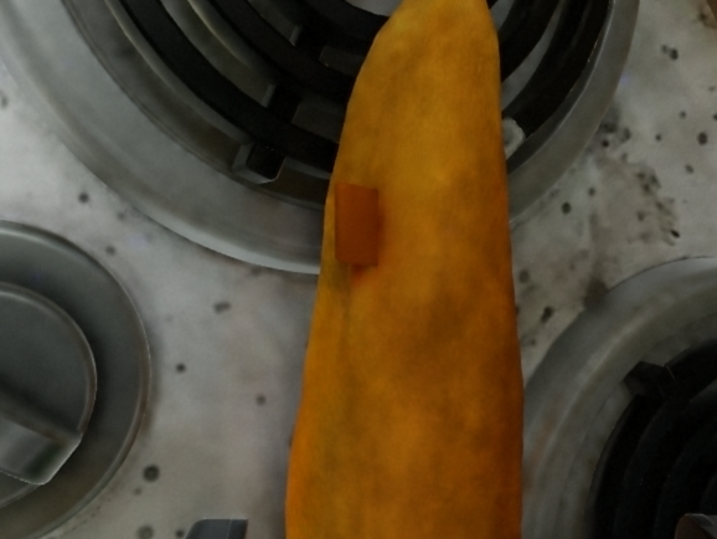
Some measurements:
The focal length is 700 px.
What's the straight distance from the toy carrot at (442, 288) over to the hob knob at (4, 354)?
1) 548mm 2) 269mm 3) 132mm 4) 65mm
4
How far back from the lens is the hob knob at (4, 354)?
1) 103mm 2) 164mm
1
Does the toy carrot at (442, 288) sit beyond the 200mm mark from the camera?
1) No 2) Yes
1
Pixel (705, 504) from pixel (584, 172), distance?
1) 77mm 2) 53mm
1
